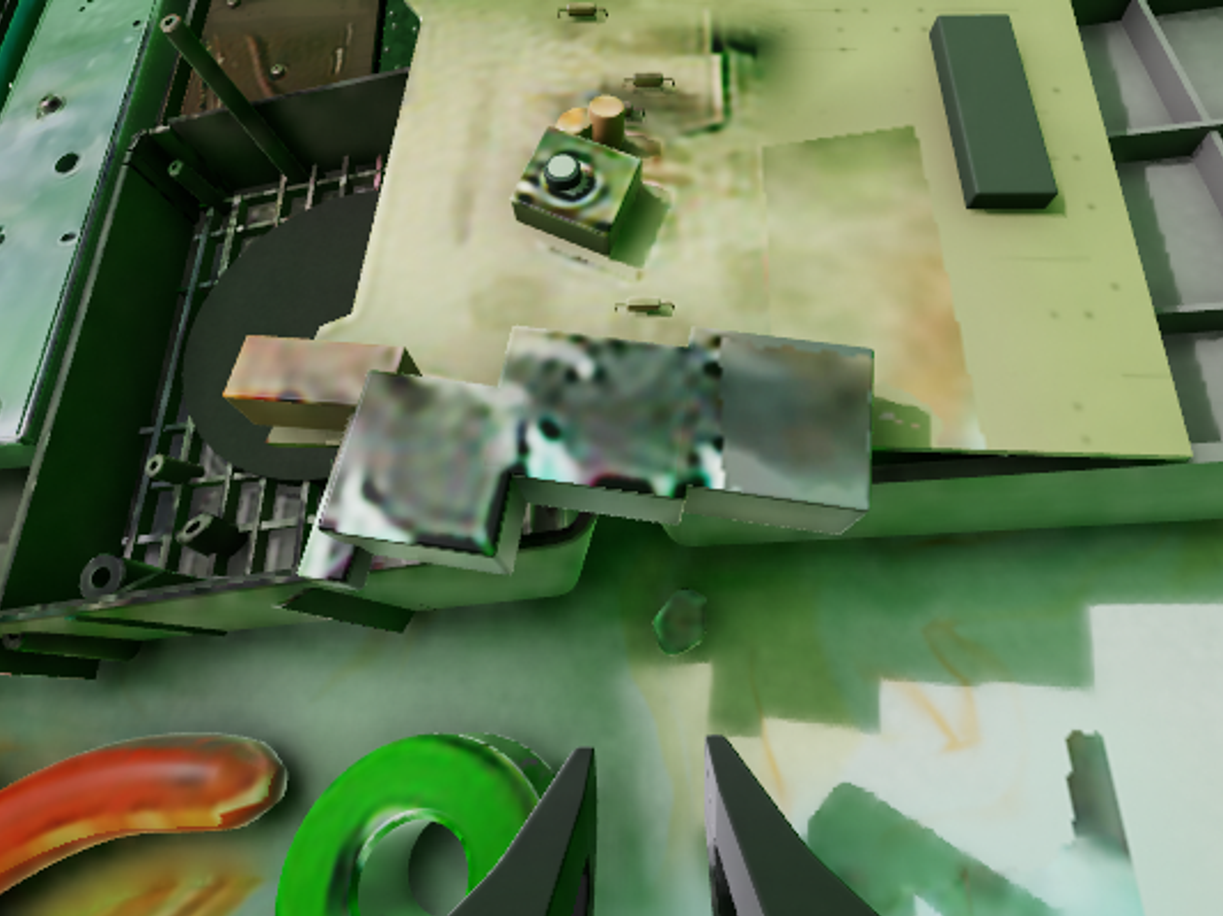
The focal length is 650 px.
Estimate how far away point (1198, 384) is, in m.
0.138
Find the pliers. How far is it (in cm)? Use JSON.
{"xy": [72, 806], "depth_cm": 13.2}
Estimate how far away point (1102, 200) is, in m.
0.105
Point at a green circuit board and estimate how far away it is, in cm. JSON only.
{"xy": [558, 164], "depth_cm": 9.9}
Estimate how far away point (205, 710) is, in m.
0.152
